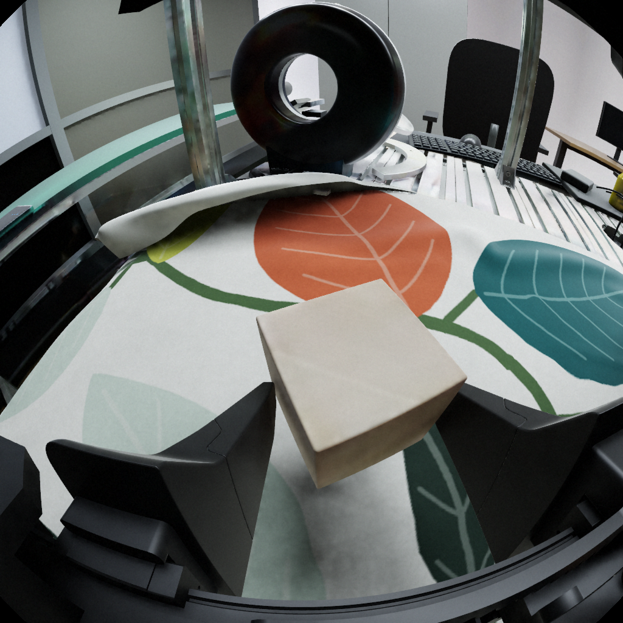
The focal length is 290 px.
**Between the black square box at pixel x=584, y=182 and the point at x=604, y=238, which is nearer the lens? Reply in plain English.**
Weighing the point at x=604, y=238 against the black square box at pixel x=584, y=182 for camera distance, the nearer is the point at x=604, y=238.

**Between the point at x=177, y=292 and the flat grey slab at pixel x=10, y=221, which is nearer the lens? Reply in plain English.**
Weighing the flat grey slab at pixel x=10, y=221 against the point at x=177, y=292 for camera distance, the nearer is the point at x=177, y=292.

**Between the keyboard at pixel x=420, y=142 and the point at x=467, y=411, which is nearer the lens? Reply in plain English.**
Weighing the point at x=467, y=411 against the keyboard at pixel x=420, y=142 for camera distance, the nearer is the point at x=467, y=411.

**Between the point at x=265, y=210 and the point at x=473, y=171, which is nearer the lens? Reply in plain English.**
Weighing the point at x=473, y=171 against the point at x=265, y=210 for camera distance, the nearer is the point at x=265, y=210.

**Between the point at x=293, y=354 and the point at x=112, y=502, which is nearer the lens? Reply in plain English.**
Weighing the point at x=112, y=502 against the point at x=293, y=354 for camera distance, the nearer is the point at x=112, y=502.

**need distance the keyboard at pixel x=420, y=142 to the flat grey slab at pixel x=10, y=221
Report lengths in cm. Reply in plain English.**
The Euclidean distance from the keyboard at pixel x=420, y=142 to the flat grey slab at pixel x=10, y=221 measures 109.7 cm.

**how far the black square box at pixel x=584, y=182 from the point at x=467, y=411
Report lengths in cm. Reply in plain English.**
The distance of the black square box at pixel x=584, y=182 from the point at x=467, y=411 is about 71.0 cm.

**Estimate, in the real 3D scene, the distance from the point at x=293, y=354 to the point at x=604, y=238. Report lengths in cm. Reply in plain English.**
The distance of the point at x=293, y=354 from the point at x=604, y=238 is about 56.4 cm.

